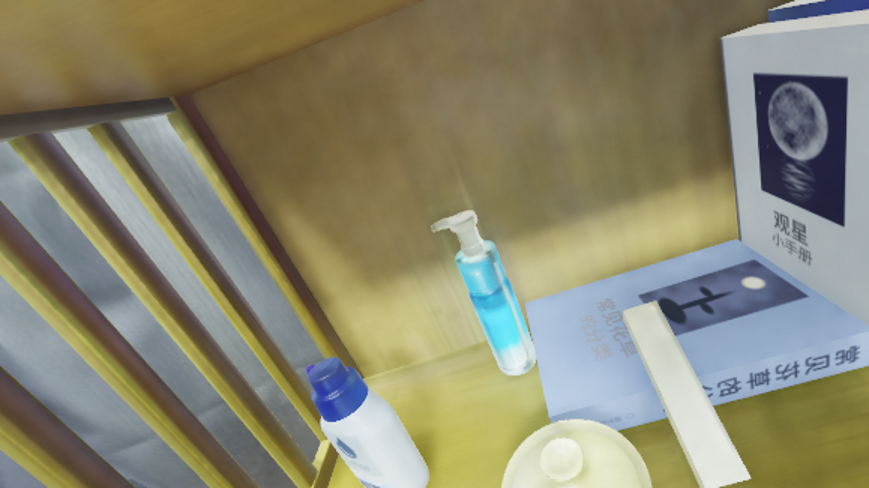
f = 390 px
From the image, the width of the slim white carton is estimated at 32 mm.
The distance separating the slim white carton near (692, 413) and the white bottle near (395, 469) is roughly 232 mm.
